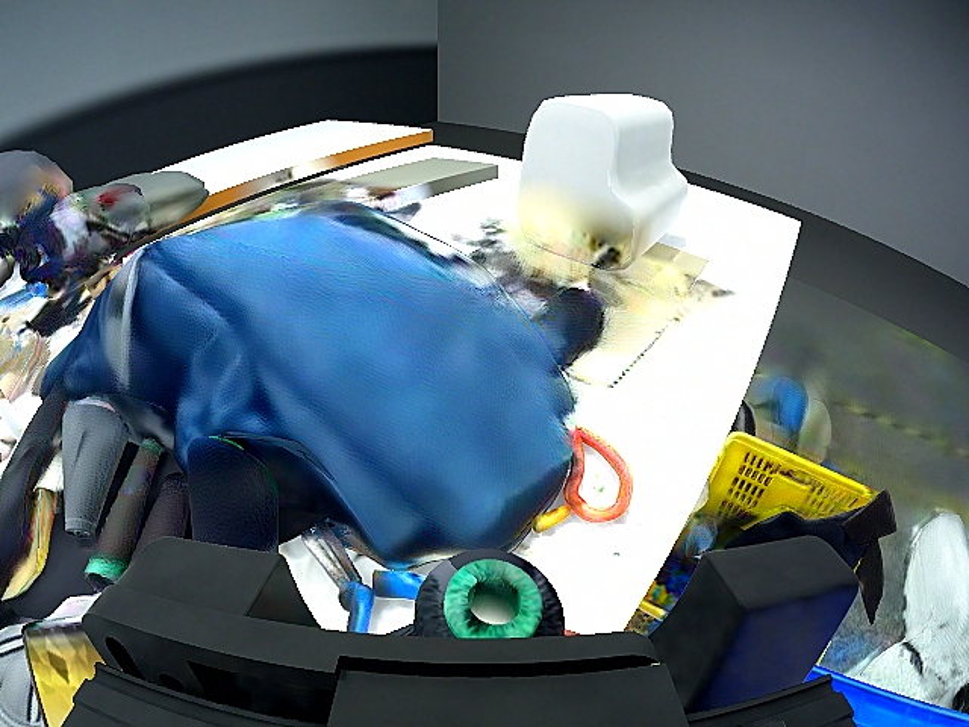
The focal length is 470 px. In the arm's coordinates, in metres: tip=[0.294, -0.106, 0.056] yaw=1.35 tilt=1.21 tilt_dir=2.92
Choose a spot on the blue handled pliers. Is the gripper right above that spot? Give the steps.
Blue handled pliers: pixel (408, 588)
Going straight down, the gripper lands at: (474, 698)
Gap right in the image ≈ -0.038 m
Gap up in the image ≈ 0.061 m
Image right, in the arm's axes = (cos(yaw), sin(yaw)) = (cos(1.35), sin(1.35)) = (0.219, 0.976)
Image up, in the arm's axes = (-sin(yaw), cos(yaw)) = (-0.976, 0.219)
Move = gap right × image right + gap up × image up = -0.038 × (0.219, 0.976) + 0.061 × (-0.976, 0.219) = (-0.068, -0.024) m
New position = tip + move = (0.294, -0.106) + (-0.068, -0.024) = (0.226, -0.130) m
Length of the move = √((-0.068)² + (-0.024)²) = 0.072 m
Lined up (within 0.02 m)? 0.072 ≥ 0.02, so no
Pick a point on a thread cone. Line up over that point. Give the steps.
Thread cone: pixel (127, 511)
Going straight down, the gripper lands at: (474, 698)
Gap right in the image ≈ -0.247 m
Gap up in the image ≈ 0.085 m
Image right, in the arm's axes = (cos(yaw), sin(yaw)) = (cos(1.35), sin(1.35)) = (0.219, 0.976)
Image up, in the arm's axes = (-sin(yaw), cos(yaw)) = (-0.976, 0.219)
Move = gap right × image right + gap up × image up = -0.247 × (0.219, 0.976) + 0.085 × (-0.976, 0.219) = (-0.137, -0.222) m
New position = tip + move = (0.294, -0.106) + (-0.137, -0.222) = (0.157, -0.328) m
Length of the move = √((-0.137)² + (-0.222)²) = 0.261 m
Lined up to begin with (within 0.02 m)? 0.261 ≥ 0.02, so no
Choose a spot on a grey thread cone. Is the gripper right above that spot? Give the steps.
Grey thread cone: pixel (90, 436)
Going straight down, the gripper lands at: (474, 698)
Gap right in the image ≈ -0.302 m
Gap up in the image ≈ 0.130 m
Image right, in the arm's axes = (cos(yaw), sin(yaw)) = (cos(1.35), sin(1.35)) = (0.219, 0.976)
Image up, in the arm's axes = (-sin(yaw), cos(yaw)) = (-0.976, 0.219)
Move = gap right × image right + gap up × image up = -0.302 × (0.219, 0.976) + 0.130 × (-0.976, 0.219) = (-0.193, -0.266) m
New position = tip + move = (0.294, -0.106) + (-0.193, -0.266) = (0.101, -0.372) m
Length of the move = √((-0.193)² + (-0.266)²) = 0.329 m
Lined up (within 0.02 m)? 0.329 ≥ 0.02, so no
